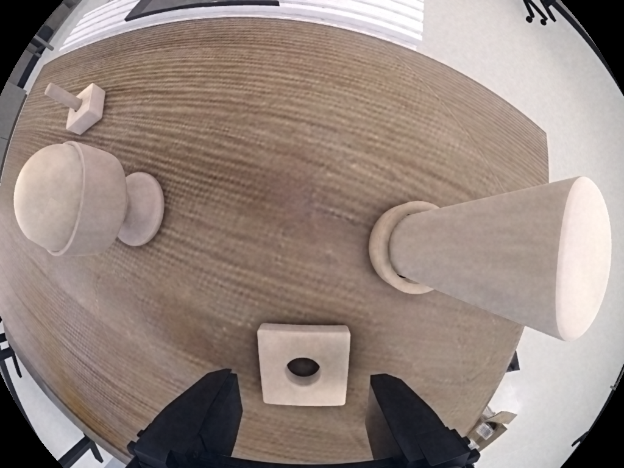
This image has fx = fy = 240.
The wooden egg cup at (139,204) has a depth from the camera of 0.099 m.
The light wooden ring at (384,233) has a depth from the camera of 0.094 m.
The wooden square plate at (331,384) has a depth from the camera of 0.099 m.
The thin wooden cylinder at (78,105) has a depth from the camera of 0.091 m.
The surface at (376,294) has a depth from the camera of 0.111 m.
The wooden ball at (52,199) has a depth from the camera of 0.041 m.
